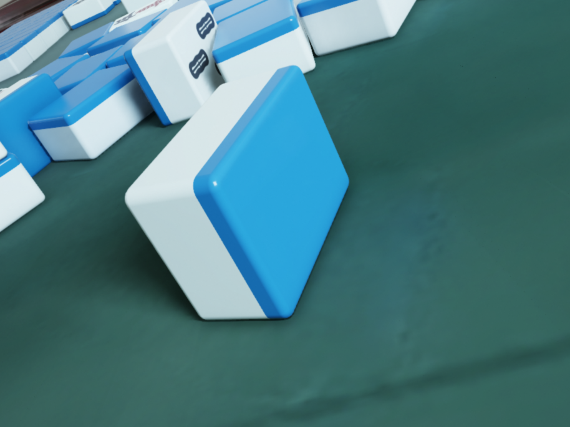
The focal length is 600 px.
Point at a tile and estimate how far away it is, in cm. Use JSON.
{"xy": [264, 169], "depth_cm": 11.3}
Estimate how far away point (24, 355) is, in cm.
14.4
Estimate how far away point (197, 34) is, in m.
0.241
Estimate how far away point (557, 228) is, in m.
0.105
